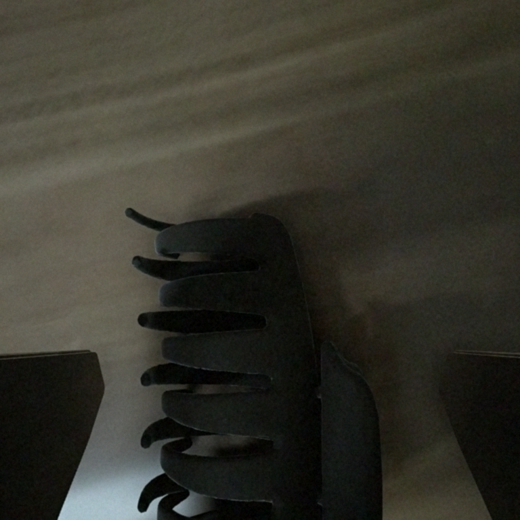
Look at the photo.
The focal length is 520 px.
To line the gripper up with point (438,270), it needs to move five centimetres to the right.
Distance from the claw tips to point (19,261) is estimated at eight centimetres.
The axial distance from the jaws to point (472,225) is four centimetres.
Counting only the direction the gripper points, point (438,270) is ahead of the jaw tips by three centimetres.
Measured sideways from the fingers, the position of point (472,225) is six centimetres to the right.
